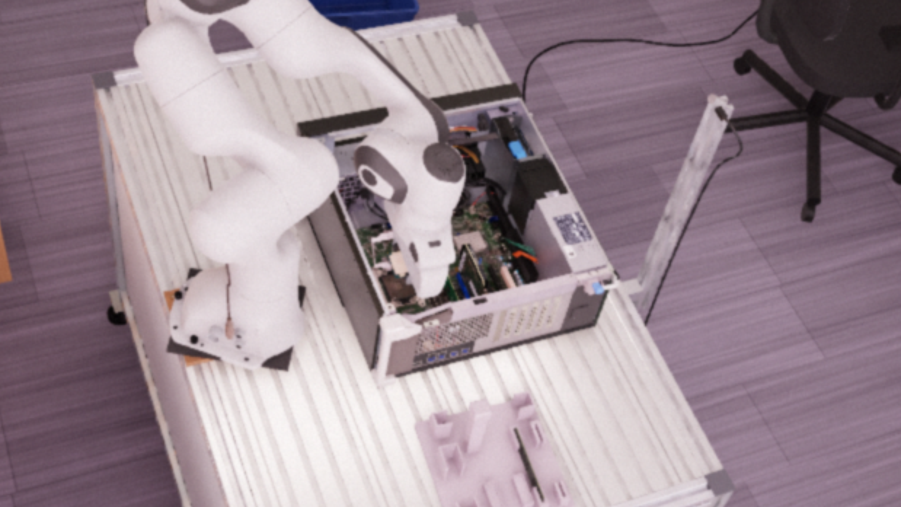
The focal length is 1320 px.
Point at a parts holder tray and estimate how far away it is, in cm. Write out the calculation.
Pixel: (462, 472)
Edges: (434, 484), (550, 444)
Size in the image = sqrt((550 - 434)**2 + (484 - 444)**2) = 123 px
Real size ~ 21.2 cm
Depth = focal length * real size / size in the image = 1320 * 21.2 / 123 = 227.5 cm
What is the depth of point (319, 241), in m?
2.382
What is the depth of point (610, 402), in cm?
227.9
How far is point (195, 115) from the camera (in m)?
1.901
